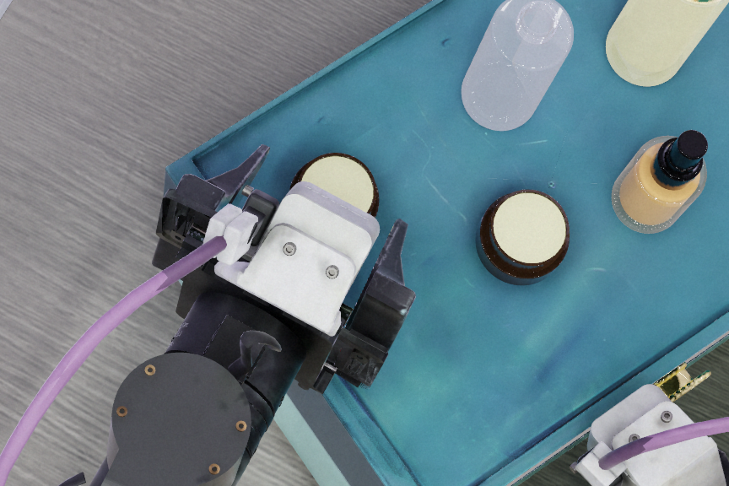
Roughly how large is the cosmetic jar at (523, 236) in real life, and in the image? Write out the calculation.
Actual size ≈ 4.9 cm
Edges: (489, 271), (558, 202)
Apparent size = √((558 − 489)² + (271 − 202)²) = 98 px
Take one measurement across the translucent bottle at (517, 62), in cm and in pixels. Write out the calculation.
Actual size ≈ 4.0 cm
Edges: (480, 43), (552, 80)
Apparent size = √((552 − 480)² + (80 − 43)²) = 81 px
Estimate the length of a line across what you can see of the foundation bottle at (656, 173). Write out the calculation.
Actual size ≈ 3.7 cm
Edges: (635, 154), (691, 204)
Apparent size = √((691 − 635)² + (204 − 154)²) = 75 px
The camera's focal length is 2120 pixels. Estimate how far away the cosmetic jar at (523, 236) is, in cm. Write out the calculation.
Depth = focal length × actual size ÷ apparent size = 2120 × 4.9 ÷ 98 = 106.0 cm
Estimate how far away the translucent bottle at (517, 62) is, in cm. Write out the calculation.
Depth = focal length × actual size ÷ apparent size = 2120 × 4.0 ÷ 81 = 104.7 cm
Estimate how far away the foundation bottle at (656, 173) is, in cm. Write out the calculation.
Depth = focal length × actual size ÷ apparent size = 2120 × 3.7 ÷ 75 = 104.6 cm
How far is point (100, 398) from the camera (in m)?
1.210
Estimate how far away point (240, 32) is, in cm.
127.7
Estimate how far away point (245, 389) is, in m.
0.936
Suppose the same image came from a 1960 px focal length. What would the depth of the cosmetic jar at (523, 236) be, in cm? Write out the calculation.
Depth = focal length × actual size ÷ apparent size = 1960 × 4.9 ÷ 98 = 98.0 cm
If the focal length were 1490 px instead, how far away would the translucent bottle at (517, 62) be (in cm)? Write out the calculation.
Depth = focal length × actual size ÷ apparent size = 1490 × 4.0 ÷ 81 = 73.6 cm
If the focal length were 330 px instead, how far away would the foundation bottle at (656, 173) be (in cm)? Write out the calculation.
Depth = focal length × actual size ÷ apparent size = 330 × 3.7 ÷ 75 = 16.3 cm
